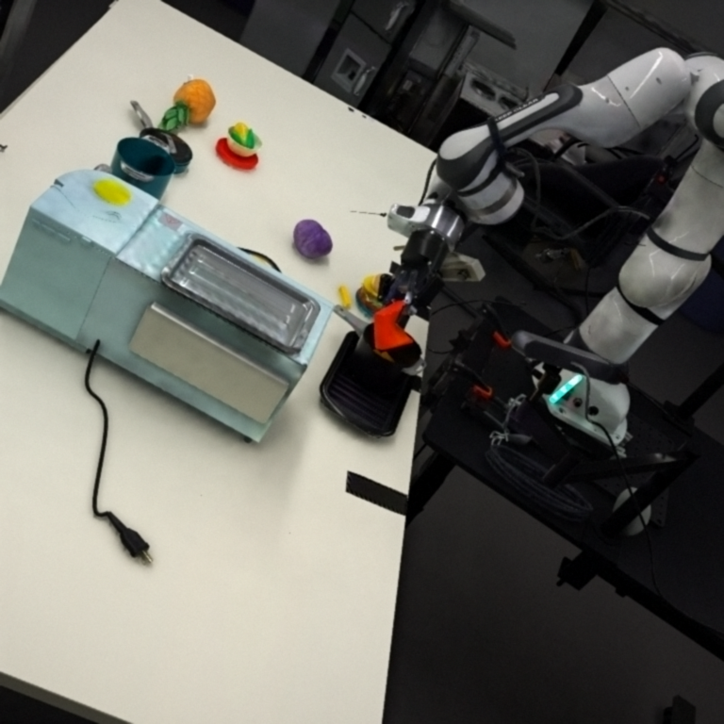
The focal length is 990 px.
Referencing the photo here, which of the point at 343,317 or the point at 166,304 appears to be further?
the point at 343,317

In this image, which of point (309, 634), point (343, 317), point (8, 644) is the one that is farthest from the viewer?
point (343, 317)

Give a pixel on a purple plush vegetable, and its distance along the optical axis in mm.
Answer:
[305,240], 1973 mm

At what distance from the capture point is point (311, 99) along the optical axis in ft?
8.277

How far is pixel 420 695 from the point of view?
7.827ft

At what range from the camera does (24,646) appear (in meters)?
1.154

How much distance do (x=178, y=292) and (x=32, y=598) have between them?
457 mm

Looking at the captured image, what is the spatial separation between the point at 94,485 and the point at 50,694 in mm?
307

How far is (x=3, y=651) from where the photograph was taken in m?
1.137

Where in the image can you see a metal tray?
[191,256]

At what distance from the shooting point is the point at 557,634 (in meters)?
2.757

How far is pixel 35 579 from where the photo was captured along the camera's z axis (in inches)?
48.03

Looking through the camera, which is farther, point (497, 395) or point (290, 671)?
point (497, 395)

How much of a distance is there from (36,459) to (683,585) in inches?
46.95

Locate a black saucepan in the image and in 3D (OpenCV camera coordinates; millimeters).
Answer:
(378, 376), at (29, 26, 1759)

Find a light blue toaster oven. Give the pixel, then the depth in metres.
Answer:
[108,248], 1.388 metres

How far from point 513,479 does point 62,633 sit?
88.5 cm

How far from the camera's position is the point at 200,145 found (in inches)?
82.97

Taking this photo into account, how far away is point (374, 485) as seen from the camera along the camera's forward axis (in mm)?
1635

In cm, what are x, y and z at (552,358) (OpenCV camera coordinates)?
(27.0, -0.5, 139.9)

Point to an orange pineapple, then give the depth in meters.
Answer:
(196,93), 2.103 meters

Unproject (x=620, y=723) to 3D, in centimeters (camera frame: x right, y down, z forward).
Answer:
(69.2, 96.6, 263.9)
